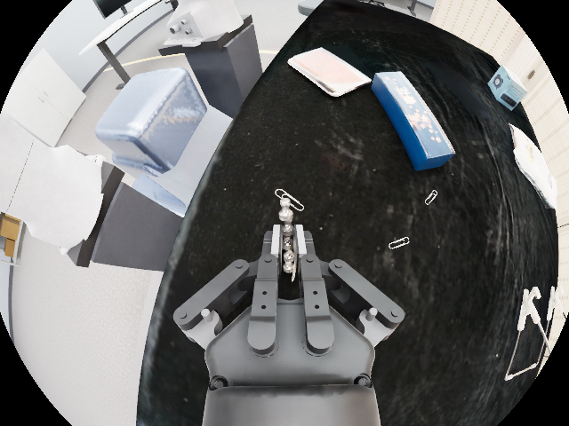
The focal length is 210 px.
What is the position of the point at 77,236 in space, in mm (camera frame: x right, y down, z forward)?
(-307, 35, 198)

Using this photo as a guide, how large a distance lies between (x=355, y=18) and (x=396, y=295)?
67.1 centimetres

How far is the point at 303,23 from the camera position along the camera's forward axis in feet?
1.195

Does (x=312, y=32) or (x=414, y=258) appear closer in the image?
(x=414, y=258)

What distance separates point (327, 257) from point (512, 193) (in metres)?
0.365

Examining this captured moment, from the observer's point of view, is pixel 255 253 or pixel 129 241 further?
pixel 129 241

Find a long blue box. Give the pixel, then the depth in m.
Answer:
(394,98), 0.225 m

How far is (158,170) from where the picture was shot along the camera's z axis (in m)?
0.410

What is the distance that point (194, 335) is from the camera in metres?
0.090

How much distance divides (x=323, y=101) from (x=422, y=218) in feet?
0.683

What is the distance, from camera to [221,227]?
0.222m

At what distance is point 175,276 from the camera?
0.685 ft

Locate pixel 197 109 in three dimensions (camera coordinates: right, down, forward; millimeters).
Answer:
(-208, -249, 426)

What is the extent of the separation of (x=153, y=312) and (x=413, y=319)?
302 millimetres

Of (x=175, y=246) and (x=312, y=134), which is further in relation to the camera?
(x=312, y=134)

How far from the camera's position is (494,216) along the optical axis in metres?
0.197

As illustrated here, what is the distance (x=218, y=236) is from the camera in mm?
220

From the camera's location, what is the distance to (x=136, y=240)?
0.318 meters
